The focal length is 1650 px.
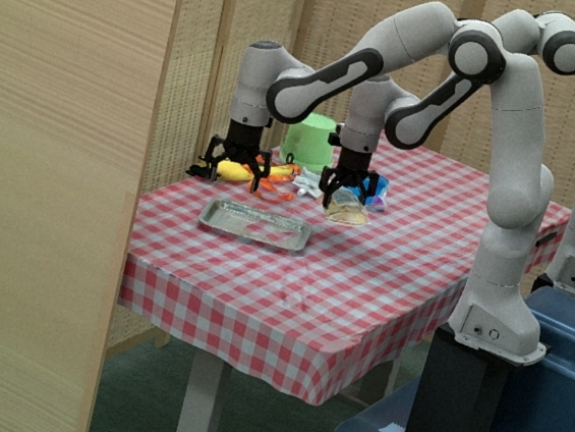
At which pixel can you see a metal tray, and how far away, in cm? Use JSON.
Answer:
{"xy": [220, 221], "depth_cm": 389.3}

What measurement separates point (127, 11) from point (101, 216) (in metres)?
0.460

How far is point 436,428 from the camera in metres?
3.676

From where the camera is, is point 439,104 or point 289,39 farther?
point 289,39

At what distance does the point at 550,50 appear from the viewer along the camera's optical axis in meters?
3.704

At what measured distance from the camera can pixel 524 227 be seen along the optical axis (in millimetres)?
3552

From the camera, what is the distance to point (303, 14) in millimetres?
4928

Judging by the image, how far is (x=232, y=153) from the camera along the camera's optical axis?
3.616 meters

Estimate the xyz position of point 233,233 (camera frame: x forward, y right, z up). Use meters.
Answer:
(3.821, -0.125, -0.041)

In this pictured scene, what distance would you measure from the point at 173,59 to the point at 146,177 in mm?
334

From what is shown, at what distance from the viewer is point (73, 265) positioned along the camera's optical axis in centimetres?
367.1

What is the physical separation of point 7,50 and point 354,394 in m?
1.683

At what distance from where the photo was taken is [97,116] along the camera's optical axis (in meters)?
3.538

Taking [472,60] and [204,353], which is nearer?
[472,60]

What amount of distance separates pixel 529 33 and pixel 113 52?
95.2 cm

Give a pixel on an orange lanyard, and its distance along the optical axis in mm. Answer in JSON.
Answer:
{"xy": [276, 177], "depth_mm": 4219}

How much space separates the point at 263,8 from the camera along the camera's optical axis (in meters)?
4.697

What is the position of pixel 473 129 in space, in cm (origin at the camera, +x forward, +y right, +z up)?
(496.1, 55.9, 25.8)

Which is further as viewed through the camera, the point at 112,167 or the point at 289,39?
the point at 289,39
